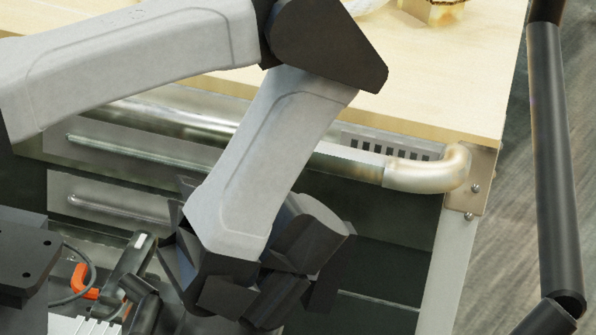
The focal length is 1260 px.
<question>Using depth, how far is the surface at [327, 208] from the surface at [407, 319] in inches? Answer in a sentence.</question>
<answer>The segment joining the surface at [327, 208] and the surface at [407, 319] has a length of 10.9 inches.</answer>
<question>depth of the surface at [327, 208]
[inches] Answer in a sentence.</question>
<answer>The estimated depth of the surface at [327, 208] from the camera is 44.3 inches.</answer>
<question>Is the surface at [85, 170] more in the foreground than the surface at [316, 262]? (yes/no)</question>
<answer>No</answer>
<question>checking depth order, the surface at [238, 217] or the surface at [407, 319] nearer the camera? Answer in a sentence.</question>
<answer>Of the surface at [238, 217] and the surface at [407, 319], nearest the camera position is the surface at [238, 217].</answer>
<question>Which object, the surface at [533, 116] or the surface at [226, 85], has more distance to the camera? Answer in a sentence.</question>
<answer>Seen from the camera, of the surface at [533, 116] and the surface at [226, 85] the further one is the surface at [226, 85].</answer>
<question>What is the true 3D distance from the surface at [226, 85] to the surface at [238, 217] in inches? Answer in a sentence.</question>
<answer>The actual distance between the surface at [226, 85] and the surface at [238, 217] is close to 10.1 inches.</answer>
